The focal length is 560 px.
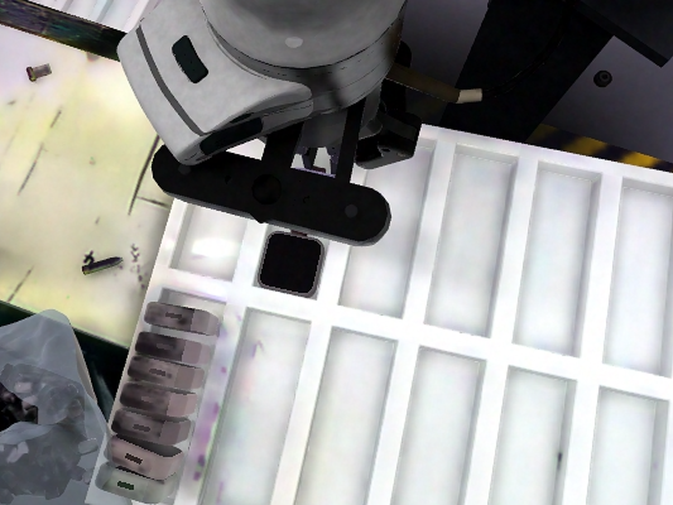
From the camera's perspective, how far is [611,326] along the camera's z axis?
0.443 m

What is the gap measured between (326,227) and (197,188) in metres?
0.066

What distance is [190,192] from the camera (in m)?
0.271

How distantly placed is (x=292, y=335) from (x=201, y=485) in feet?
0.415

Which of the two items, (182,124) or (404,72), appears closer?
(182,124)

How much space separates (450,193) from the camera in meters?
0.467

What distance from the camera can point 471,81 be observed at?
80.3cm

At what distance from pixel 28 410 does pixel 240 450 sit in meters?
0.164

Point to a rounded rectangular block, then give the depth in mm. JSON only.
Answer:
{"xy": [136, 365], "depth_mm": 387}

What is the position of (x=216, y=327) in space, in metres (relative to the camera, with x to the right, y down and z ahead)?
(-0.093, 0.058, 0.430)

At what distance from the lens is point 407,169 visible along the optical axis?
471 mm

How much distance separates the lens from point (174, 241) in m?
0.439

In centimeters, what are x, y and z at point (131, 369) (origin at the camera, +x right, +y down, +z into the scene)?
(-14.3, 8.2, 38.7)

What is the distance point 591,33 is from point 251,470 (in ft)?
1.770

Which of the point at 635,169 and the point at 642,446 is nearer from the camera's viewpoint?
the point at 642,446

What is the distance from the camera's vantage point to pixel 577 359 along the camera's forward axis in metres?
0.421

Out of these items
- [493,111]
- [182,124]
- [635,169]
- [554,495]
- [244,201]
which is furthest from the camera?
[493,111]

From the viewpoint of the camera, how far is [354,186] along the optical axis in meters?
0.268
